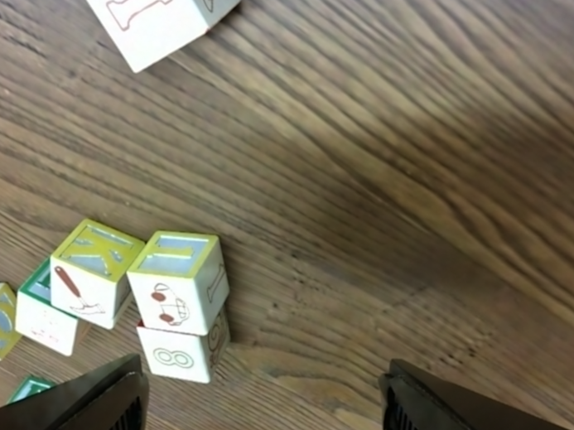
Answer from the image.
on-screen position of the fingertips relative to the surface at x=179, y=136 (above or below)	below
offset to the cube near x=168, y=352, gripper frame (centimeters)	left: 4, down: 4 and forward: 7
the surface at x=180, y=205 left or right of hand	left
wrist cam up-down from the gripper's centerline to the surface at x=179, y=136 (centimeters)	up: 6
